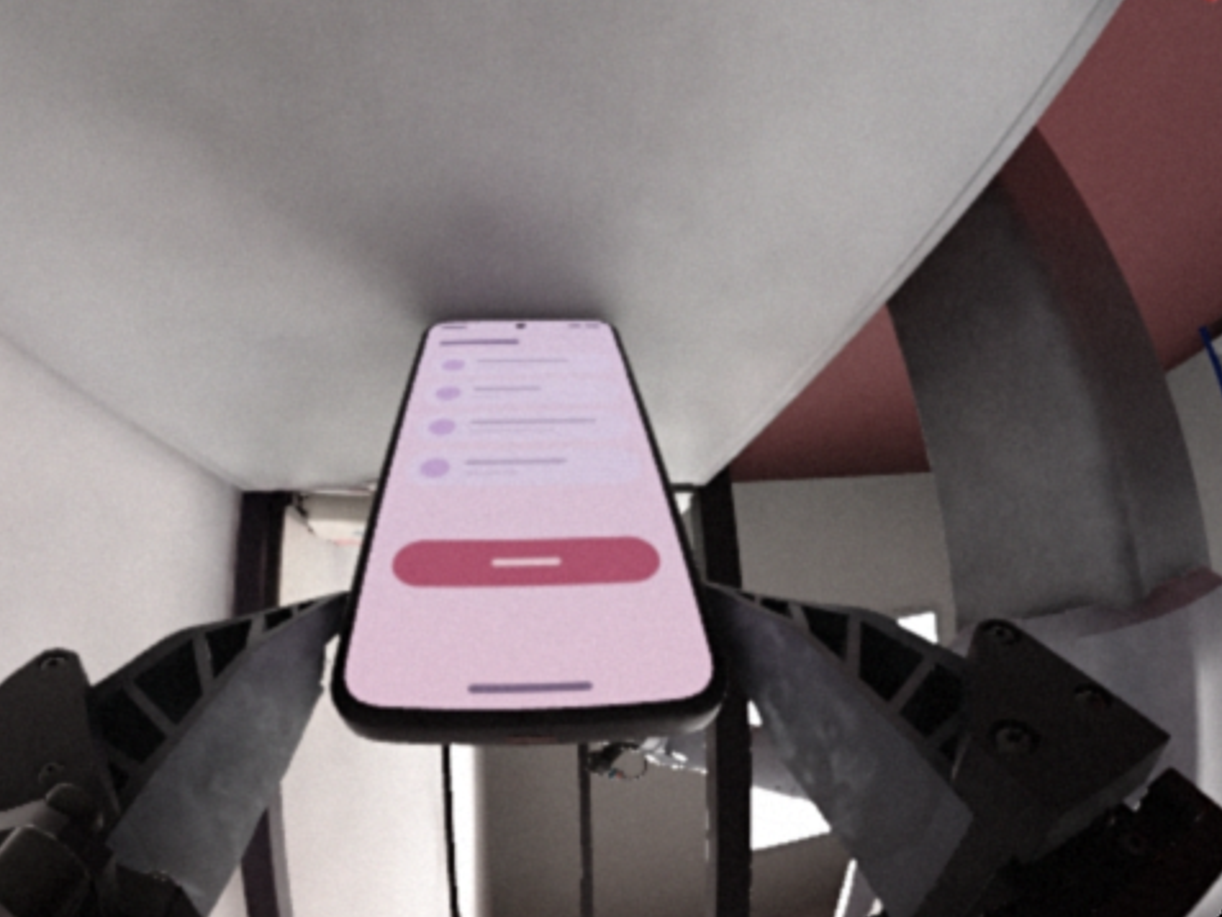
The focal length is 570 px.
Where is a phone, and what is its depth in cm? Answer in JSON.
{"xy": [517, 553], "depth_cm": 11.8}
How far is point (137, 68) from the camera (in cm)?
9.0
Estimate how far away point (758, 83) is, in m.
0.11
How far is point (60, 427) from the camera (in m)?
0.22
